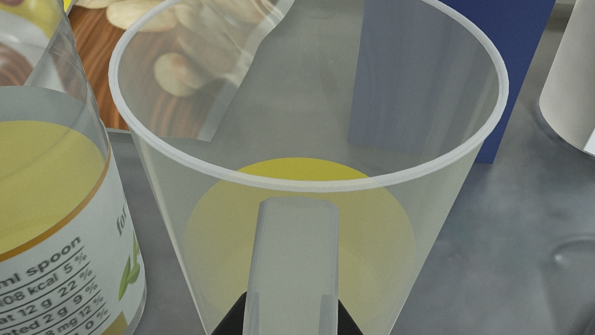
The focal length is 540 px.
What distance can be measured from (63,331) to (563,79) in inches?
9.84

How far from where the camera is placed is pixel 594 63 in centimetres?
25.0

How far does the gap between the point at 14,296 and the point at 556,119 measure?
259 mm

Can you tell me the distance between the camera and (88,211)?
146 mm

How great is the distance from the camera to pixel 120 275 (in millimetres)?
172

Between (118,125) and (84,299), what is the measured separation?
0.375ft

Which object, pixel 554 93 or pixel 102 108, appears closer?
pixel 102 108

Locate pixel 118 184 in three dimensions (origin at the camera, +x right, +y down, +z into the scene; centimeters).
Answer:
(-5.6, 0.5, 16.8)

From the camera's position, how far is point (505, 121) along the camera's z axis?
0.248 metres

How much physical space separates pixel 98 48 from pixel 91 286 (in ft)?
0.499

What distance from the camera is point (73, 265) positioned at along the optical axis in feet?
0.484

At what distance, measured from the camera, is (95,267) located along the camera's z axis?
0.157 metres

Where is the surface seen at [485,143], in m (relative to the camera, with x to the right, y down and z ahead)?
(0.090, -0.011, 0.258)

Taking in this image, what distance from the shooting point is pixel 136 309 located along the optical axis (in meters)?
0.190

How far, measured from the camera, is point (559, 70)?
0.275 m

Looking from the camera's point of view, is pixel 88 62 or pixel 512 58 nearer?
pixel 512 58

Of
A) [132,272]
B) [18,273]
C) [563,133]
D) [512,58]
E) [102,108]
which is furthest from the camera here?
[563,133]

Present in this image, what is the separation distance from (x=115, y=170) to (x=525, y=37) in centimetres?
16.7

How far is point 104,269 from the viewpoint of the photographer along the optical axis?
0.161m

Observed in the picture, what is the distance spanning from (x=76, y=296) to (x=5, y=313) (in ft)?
0.063

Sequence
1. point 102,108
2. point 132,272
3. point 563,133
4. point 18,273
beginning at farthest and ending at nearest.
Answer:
point 563,133 → point 102,108 → point 132,272 → point 18,273

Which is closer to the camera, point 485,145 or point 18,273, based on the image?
point 18,273

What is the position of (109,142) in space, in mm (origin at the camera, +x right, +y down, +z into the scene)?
(-57, -7, 160)
